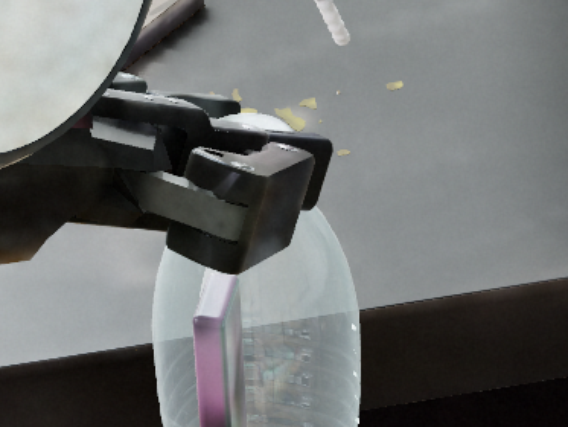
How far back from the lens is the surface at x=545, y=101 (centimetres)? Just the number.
120.3
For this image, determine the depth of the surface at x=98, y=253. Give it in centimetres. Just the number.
111.9
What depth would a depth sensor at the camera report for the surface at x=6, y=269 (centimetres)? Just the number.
111.2
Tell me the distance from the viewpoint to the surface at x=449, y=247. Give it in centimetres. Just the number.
111.6
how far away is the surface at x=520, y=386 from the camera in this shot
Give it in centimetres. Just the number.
141.4
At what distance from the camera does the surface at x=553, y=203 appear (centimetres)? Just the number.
114.0
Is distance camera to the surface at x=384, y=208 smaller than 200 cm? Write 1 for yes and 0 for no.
1
